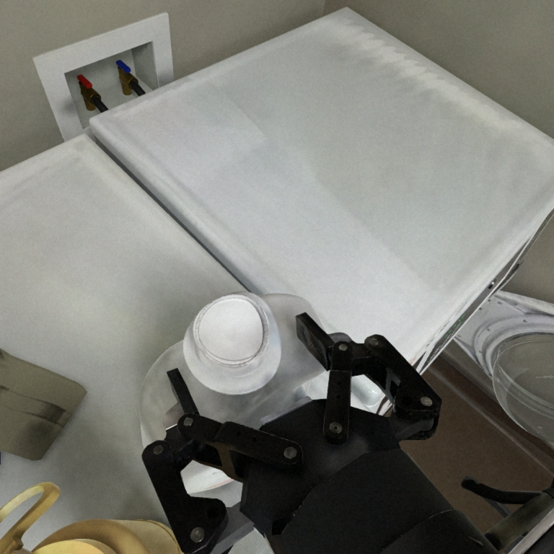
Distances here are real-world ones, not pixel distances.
The Euclidean distance from point x=373, y=353 to point x=195, y=385 measures 0.121 meters.
Between point x=262, y=400 and point x=472, y=448, the one that comes first in depth is point x=262, y=400.
When point x=58, y=420 and point x=376, y=350 are compared by distance to the camera, the closer is point x=376, y=350.
The distance between the lens and point x=195, y=385 is 0.284 meters.
Point x=373, y=353 sits 0.245 meters from the camera.
Seen from the camera, point x=273, y=352 lies at a depth of 0.262 meters.
